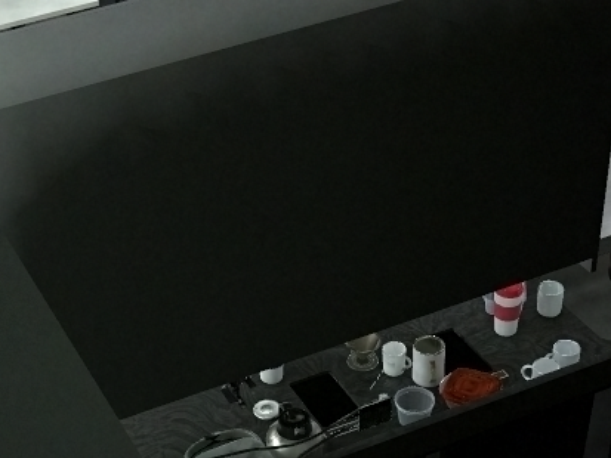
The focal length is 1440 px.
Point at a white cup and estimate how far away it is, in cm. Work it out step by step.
Location: (428, 359)
Edge pixels: (429, 335), (429, 386)
Apparent span = 386 - 335 = 51 px
Actual span ≈ 15.3 cm
Distance from the camera = focal length · actual span / apparent span = 1440 · 15.3 / 51 = 432.0 cm
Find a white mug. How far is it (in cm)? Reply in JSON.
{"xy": [395, 364], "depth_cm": 434.3}
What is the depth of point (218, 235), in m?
3.364
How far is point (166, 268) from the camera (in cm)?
335.2
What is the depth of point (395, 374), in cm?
437.0
